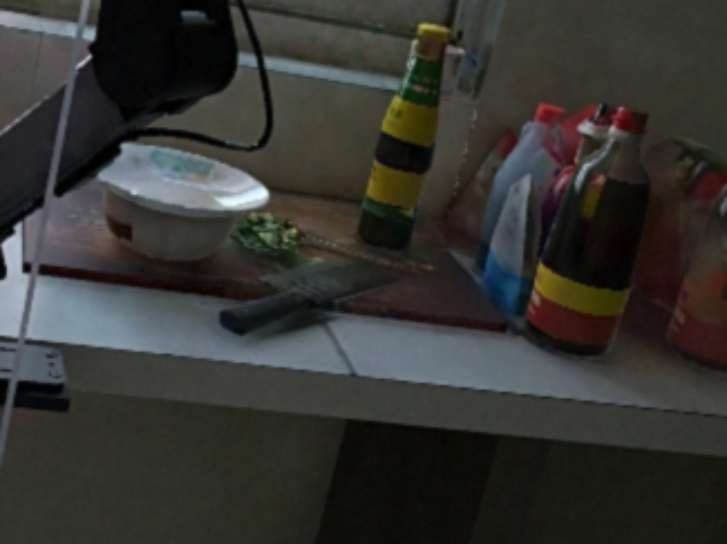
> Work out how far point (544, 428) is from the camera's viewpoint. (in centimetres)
Approx. 148 cm.
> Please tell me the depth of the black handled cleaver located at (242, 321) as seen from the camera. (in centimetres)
Approx. 141 cm.
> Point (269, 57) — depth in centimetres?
Approx. 189 cm.
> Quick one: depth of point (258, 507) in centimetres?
Approx. 205 cm.
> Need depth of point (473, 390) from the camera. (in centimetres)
Approx. 144 cm.
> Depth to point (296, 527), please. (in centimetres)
Approx. 208 cm.
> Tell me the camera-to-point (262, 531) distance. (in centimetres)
Approx. 206 cm.
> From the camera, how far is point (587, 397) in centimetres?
Approx. 149 cm.
